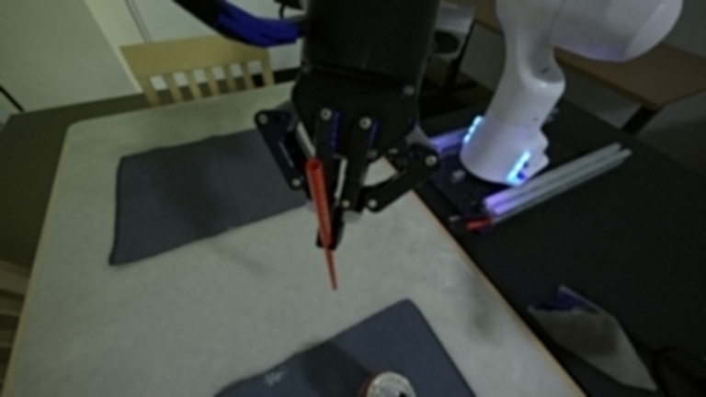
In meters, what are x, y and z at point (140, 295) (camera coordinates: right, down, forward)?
(-0.366, 0.167, 0.476)

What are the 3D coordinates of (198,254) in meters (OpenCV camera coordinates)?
(-0.298, 0.107, 0.531)

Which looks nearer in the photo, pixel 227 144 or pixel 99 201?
pixel 99 201

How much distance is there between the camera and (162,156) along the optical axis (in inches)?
27.37

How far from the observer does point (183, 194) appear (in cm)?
62.2

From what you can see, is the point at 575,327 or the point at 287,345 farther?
the point at 575,327

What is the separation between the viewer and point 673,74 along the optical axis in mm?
1220

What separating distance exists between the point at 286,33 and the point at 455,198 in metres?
0.628

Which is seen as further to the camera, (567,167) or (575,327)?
(567,167)

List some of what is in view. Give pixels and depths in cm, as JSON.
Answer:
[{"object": "blue placemat", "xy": [235, 190], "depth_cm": 63.6}, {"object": "red tube", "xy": [325, 233], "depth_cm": 19.3}, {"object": "cloth", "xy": [591, 327], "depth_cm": 46.9}, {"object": "chair", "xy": [170, 59], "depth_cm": 86.2}]

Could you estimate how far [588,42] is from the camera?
419 millimetres

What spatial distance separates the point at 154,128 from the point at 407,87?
0.863 metres

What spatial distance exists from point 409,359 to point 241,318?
279 mm

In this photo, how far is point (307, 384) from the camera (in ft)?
1.309

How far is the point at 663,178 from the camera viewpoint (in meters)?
0.779

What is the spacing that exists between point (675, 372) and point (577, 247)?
0.790ft

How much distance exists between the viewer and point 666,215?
0.689 m

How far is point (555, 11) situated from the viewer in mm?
430
